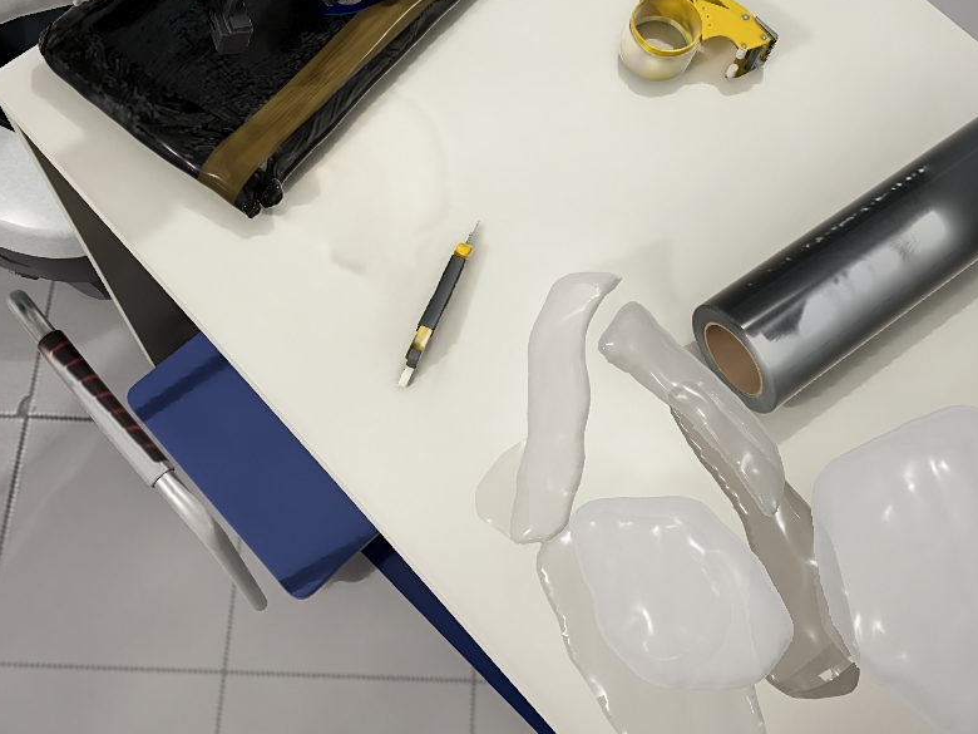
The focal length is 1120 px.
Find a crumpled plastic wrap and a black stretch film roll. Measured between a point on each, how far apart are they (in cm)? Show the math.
Crumpled plastic wrap: pixel (687, 616), depth ≈ 91.1 cm
Black stretch film roll: pixel (757, 313), depth ≈ 100.2 cm
Gap across the image ≈ 25.4 cm
Depth gap = 100.2 − 91.1 = 9.1 cm
Distance = √(gap across the image² + depth gap²) = √(25.4² + 9.1²) = 27.0 cm
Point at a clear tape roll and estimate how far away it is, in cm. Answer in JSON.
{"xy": [655, 68], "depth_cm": 119.2}
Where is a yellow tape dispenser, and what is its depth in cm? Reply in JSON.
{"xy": [741, 28], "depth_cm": 118.6}
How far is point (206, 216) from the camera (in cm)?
111.0
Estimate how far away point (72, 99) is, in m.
1.150
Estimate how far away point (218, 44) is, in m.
1.067
